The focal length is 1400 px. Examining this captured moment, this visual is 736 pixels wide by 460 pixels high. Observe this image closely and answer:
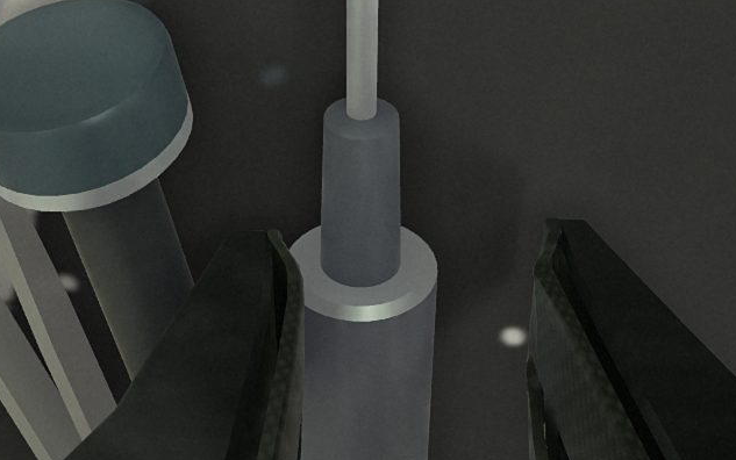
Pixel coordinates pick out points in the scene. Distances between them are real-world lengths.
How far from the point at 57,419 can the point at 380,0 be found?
0.189 ft

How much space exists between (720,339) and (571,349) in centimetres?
5.0

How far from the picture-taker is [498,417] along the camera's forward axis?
14.8cm

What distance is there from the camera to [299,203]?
0.128 meters

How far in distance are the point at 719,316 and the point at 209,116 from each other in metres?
0.054

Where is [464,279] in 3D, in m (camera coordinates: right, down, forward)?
(0.009, 0.005, 0.134)

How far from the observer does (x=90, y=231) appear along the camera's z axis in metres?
0.113

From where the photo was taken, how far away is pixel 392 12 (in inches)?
4.50

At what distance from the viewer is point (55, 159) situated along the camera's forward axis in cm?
10.2

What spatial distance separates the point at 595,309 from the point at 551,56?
27 millimetres

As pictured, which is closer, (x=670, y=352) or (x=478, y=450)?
(x=670, y=352)

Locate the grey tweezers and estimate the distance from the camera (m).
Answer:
(78, 371), 0.135 m

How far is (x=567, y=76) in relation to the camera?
0.119 m

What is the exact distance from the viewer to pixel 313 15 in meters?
0.115

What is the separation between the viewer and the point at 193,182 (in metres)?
0.126

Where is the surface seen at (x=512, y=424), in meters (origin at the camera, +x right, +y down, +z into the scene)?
(0.015, 0.021, 0.148)

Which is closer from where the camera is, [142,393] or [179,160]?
[142,393]

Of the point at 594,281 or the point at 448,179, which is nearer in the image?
the point at 594,281
